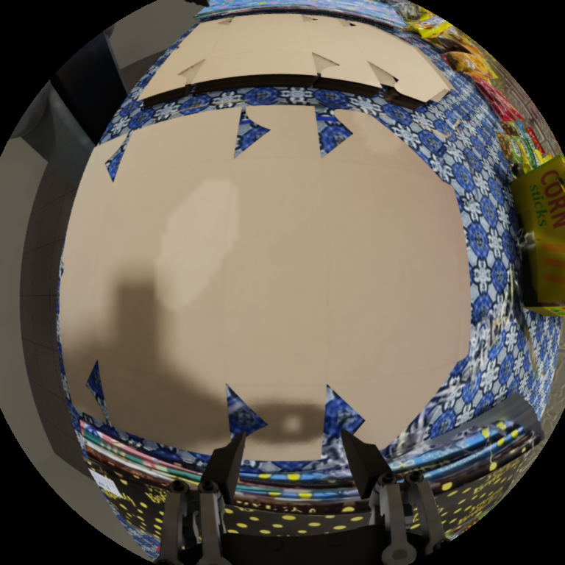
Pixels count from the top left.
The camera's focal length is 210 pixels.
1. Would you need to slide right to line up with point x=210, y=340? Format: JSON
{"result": false}
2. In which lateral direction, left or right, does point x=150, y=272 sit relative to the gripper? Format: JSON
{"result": "left"}
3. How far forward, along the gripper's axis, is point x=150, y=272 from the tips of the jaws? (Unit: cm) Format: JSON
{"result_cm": 1.0}
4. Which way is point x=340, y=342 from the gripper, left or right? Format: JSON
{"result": "right"}
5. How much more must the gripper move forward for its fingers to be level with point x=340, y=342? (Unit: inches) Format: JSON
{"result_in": 0.4}
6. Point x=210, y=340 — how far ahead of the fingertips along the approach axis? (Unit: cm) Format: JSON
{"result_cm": 1.0}
